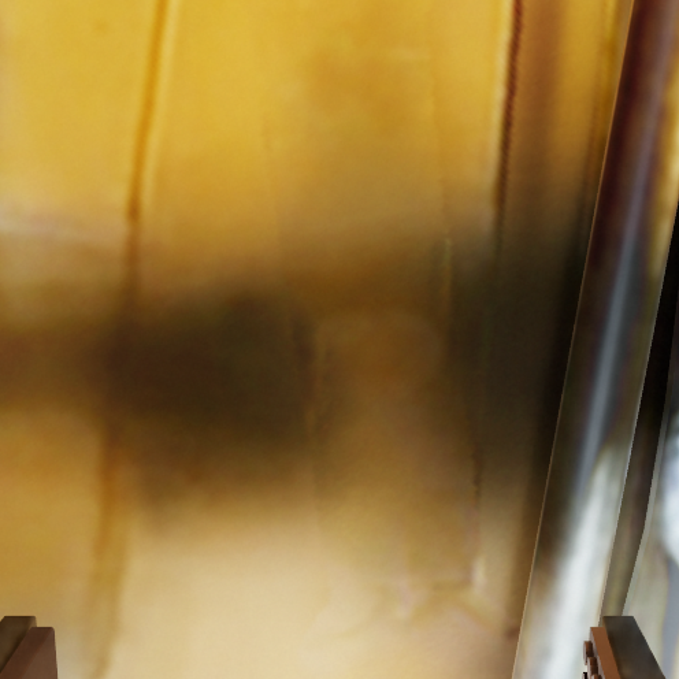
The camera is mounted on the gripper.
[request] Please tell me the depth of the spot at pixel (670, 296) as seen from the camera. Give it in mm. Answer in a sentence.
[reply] The spot at pixel (670, 296) appears at a camera distance of 181 millimetres.
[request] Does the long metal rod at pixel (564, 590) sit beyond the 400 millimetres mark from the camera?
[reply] Nope
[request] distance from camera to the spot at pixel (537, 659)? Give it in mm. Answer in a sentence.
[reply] In camera coordinates, the spot at pixel (537, 659) has a depth of 185 millimetres.
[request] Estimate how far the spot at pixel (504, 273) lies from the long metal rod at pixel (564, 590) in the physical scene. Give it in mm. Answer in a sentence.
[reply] Measured in 3D, the distance from the long metal rod at pixel (564, 590) to the spot at pixel (504, 273) is 54 millimetres.
